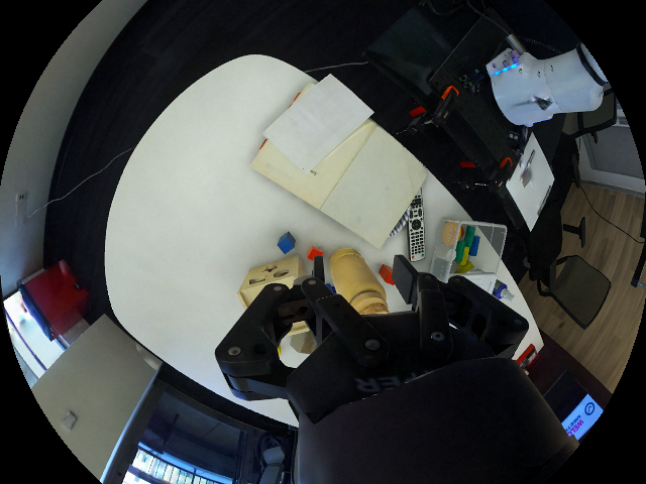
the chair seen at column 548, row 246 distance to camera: 1.01 m
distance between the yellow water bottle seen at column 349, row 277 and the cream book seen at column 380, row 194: 0.21 m
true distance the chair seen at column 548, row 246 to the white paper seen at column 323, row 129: 1.68 m
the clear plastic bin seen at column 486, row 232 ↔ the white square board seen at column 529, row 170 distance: 0.23 m
